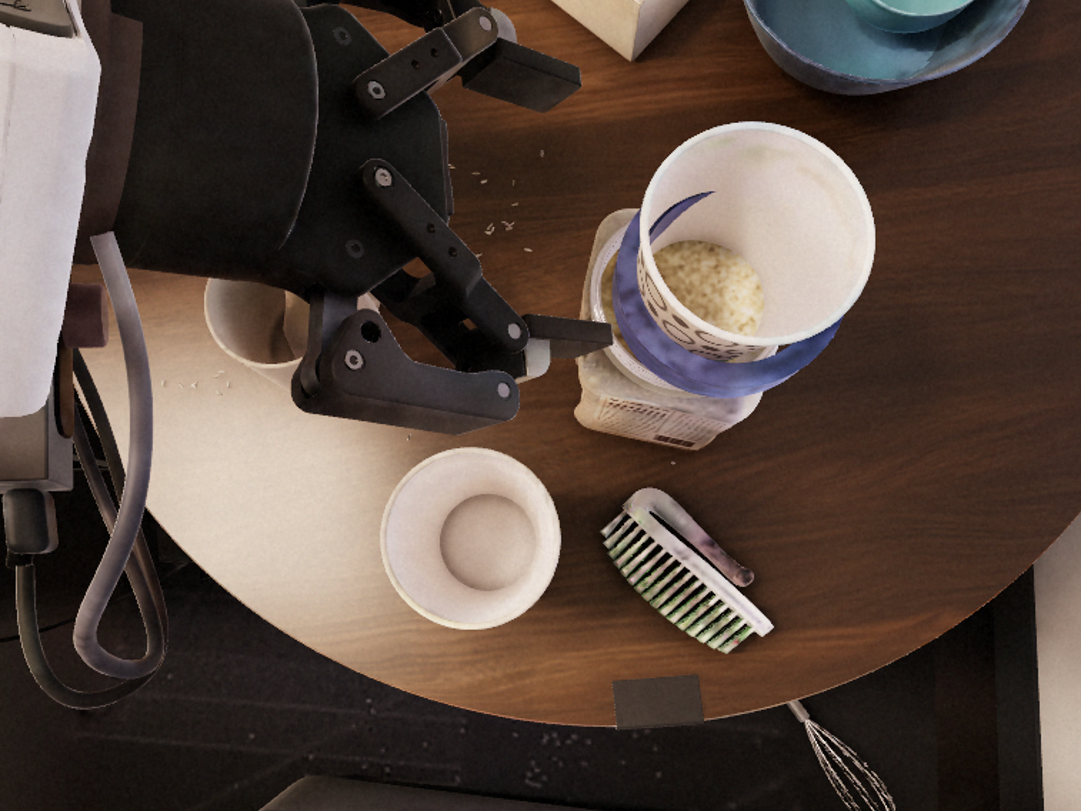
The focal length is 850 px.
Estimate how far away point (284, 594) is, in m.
0.53
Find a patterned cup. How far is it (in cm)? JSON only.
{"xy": [767, 207], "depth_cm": 36.8}
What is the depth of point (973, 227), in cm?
53.3
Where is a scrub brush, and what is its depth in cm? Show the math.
Position in the image: (689, 529)
Endpoints: (619, 513), (749, 633)
Span in pixels = sqrt((749 - 619)^2 + (633 - 513)^2) = 177 px
Real span ≈ 10.0 cm
Depth = focal length * real span / span in pixels = 850 * 10.0 / 177 = 48.0 cm
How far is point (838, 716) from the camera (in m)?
1.48
